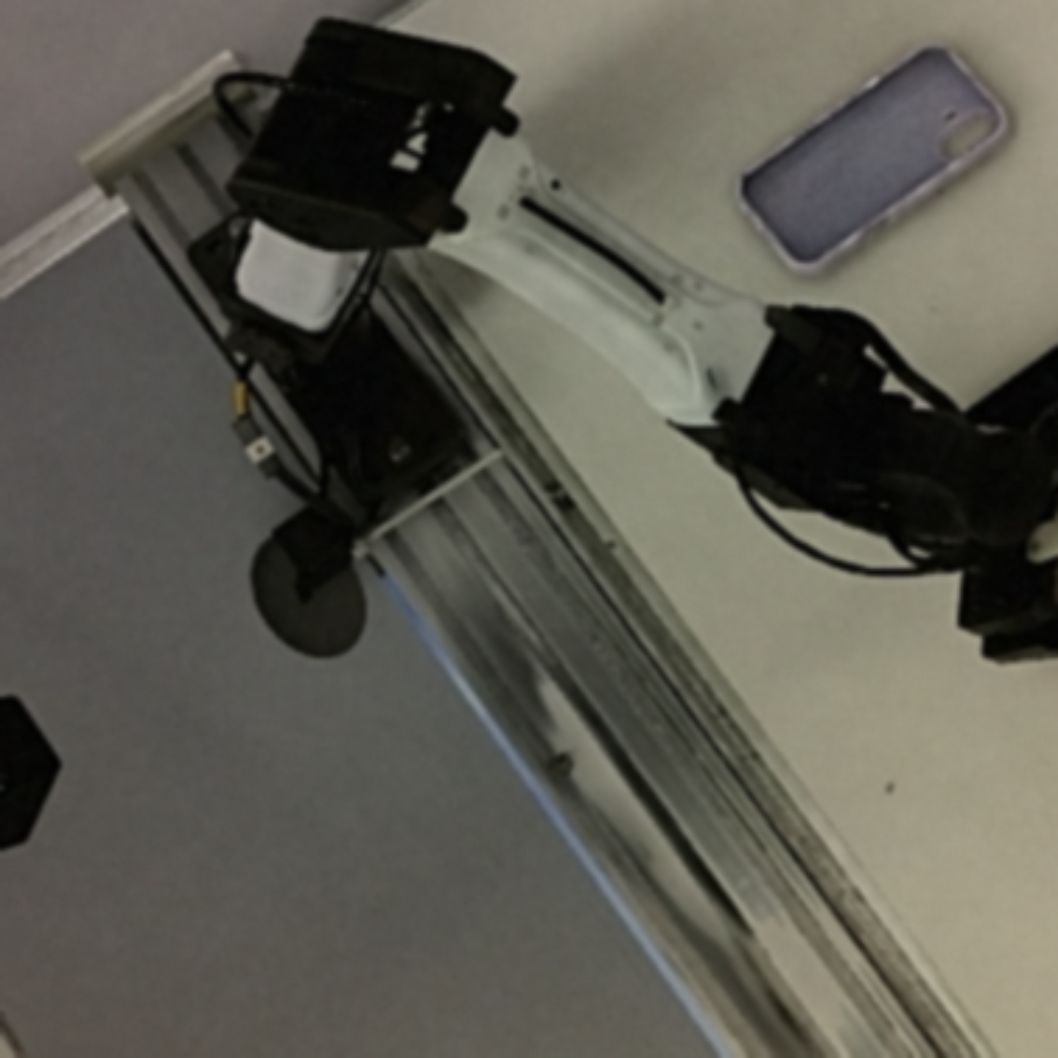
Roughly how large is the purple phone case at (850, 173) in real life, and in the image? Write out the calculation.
True size ≈ 15.3 cm
Edge pixels: (764, 235), (979, 81)
Size in the image = √((979 - 764)² + (235 - 81)²) = 264 px
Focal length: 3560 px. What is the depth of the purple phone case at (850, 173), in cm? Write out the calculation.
Distance from the camera = focal length · true size / size in the image = 3560 · 15.3 / 264 = 206.3 cm
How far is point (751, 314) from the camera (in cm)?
167.6
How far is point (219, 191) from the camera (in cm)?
210.1
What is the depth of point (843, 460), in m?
1.708
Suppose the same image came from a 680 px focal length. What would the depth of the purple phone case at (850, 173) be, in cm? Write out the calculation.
Distance from the camera = focal length · true size / size in the image = 680 · 15.3 / 264 = 39.4 cm
